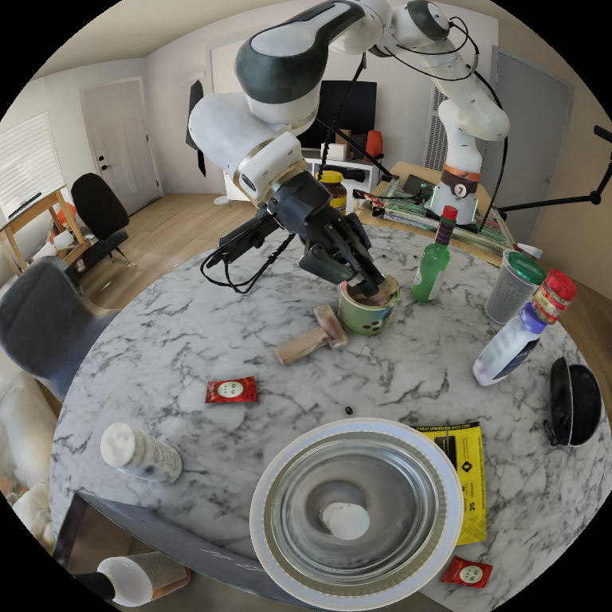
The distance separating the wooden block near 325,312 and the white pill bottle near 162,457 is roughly 29.7 centimetres.
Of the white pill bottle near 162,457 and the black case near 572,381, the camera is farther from the black case.
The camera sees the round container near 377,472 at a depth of 15.6 centimetres.
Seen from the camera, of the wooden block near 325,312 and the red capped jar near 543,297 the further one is the wooden block.
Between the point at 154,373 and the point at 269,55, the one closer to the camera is the point at 269,55.
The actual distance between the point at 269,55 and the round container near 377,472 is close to 37.7 centimetres.
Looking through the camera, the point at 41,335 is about 56.0 centimetres away.
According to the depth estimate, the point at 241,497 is 20.4 centimetres from the camera.
